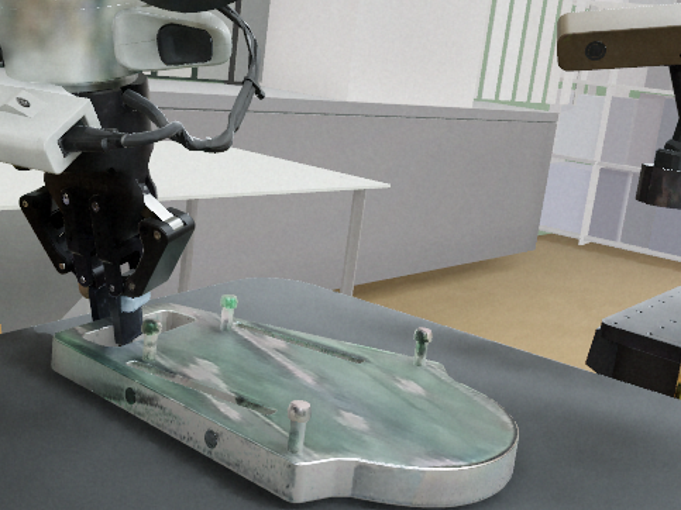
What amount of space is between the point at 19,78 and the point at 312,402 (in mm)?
243

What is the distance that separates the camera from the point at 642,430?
0.556 m

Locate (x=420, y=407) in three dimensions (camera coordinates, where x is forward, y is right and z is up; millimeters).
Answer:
(488, 46, -87)

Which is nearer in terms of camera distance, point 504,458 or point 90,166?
point 504,458

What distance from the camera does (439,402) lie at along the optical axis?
0.500 meters

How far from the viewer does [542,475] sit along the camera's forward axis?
1.563ft

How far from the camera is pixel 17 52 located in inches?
17.96

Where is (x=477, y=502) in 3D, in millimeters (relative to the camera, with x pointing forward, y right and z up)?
(438, 69, -125)

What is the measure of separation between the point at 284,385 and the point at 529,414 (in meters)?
0.169

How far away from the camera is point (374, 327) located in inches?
27.20

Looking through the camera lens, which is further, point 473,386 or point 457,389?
point 473,386

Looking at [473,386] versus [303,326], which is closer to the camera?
[473,386]

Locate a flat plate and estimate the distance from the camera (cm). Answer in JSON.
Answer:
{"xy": [434, 452], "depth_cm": 43.4}

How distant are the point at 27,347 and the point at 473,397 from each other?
29.1 centimetres

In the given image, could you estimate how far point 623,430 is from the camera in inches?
21.75

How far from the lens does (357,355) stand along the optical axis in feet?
1.838

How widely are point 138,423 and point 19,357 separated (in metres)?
0.119

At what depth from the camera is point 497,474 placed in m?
0.440
